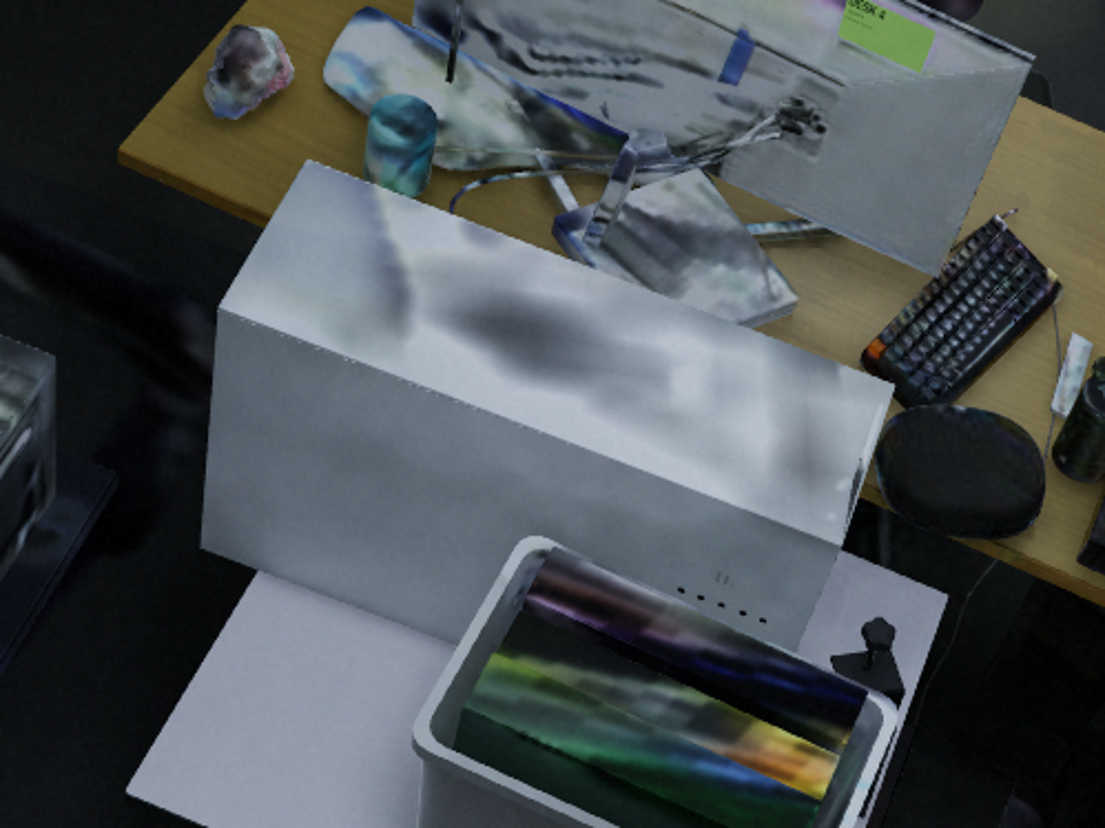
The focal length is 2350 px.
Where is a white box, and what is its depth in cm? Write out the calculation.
Location: (559, 423)
Opposite edges: (215, 338), (829, 574)
Size in the image = sqrt((829 - 215)^2 + (574 - 338)^2) = 658 px
True size ≈ 66.4 cm
Depth = focal length * true size / size in the image = 2350 * 66.4 / 658 = 237.1 cm
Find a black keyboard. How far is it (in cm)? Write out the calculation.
Location: (995, 280)
Opposite edges: (925, 286), (998, 359)
Size in the image = sqrt((998 - 925)^2 + (359 - 286)^2) = 103 px
True size ≈ 12.9 cm
Depth = focal length * true size / size in the image = 2350 * 12.9 / 103 = 294.3 cm
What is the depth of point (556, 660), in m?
2.302
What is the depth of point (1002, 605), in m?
3.684
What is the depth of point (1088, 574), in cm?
277.4
